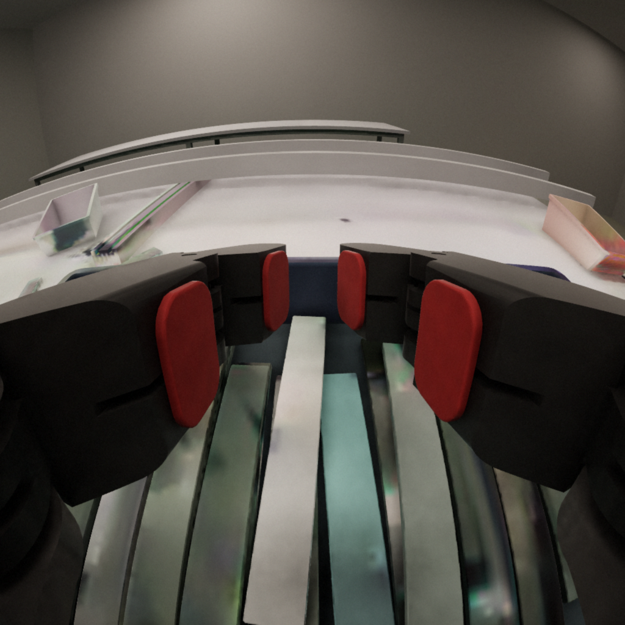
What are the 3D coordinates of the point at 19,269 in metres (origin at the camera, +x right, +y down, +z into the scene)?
(-0.473, -0.070, 0.337)

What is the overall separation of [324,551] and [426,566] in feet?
0.15

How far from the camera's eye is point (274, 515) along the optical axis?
0.11 metres

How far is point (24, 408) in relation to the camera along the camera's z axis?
0.113ft

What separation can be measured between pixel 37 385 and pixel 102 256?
349 millimetres

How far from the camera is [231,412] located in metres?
0.16

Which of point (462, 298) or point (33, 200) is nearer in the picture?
point (462, 298)

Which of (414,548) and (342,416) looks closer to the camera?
(414,548)

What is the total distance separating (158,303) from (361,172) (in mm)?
544

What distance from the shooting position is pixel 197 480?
0.13 m

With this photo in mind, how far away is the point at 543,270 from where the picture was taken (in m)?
0.20

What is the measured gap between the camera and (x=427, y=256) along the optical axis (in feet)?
0.31

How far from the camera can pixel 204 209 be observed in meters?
0.46

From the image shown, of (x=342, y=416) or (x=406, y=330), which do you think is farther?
(x=342, y=416)

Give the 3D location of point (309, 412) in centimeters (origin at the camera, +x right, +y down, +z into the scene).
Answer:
(-0.1, 5.3, 15.9)

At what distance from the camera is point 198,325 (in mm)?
73

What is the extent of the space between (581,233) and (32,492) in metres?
0.56
